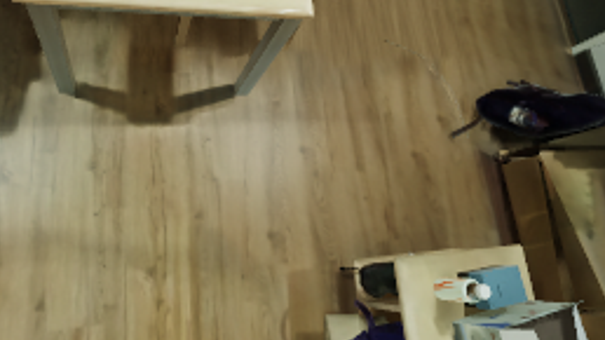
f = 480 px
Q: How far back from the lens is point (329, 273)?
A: ~2.01m
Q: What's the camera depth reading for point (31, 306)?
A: ~1.65m
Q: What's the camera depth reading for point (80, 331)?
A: ~1.69m
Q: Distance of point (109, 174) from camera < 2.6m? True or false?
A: True
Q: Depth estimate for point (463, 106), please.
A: ~2.38m
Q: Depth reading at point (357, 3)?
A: ~2.29m
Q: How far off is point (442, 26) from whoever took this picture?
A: ~2.44m
